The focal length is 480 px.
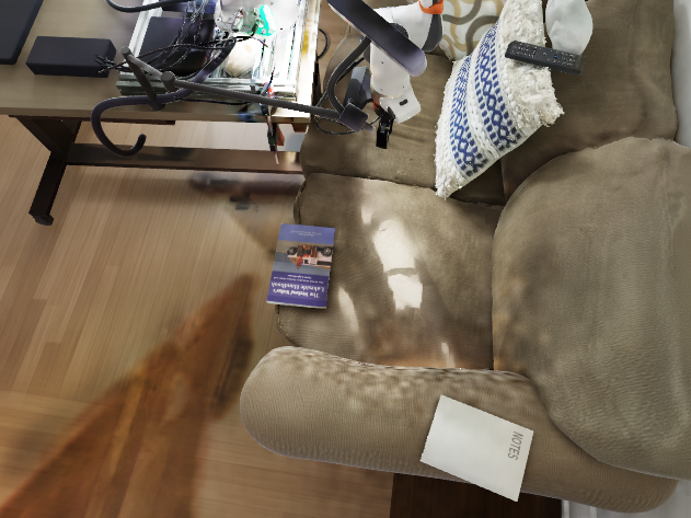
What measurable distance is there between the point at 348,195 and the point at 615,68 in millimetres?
754

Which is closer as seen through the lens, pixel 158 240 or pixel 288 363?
pixel 288 363

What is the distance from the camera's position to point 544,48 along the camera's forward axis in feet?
3.67

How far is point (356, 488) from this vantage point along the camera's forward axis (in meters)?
1.57

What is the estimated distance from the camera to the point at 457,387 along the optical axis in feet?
3.24

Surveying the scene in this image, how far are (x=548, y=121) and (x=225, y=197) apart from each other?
131.7 cm

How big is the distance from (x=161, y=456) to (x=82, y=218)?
98.8 centimetres

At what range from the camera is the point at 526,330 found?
1.04 meters

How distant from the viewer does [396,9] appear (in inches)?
39.74

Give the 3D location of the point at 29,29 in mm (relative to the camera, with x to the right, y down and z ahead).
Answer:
(-877, -639, 1346)

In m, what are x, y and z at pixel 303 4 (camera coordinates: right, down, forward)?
(-0.114, -0.705, 1.319)

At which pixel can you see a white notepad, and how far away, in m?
[485,456], 0.913 m

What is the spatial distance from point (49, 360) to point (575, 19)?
6.401 ft

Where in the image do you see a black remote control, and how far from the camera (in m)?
[571, 65], 1.098 m

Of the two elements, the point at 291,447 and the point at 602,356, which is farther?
the point at 291,447

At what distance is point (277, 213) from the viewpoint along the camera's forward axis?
1.94m

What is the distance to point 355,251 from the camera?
1.34 meters

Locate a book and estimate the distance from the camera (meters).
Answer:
[303, 254], 1.330 meters

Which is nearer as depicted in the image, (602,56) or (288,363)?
(288,363)

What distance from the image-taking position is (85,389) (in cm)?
171.7
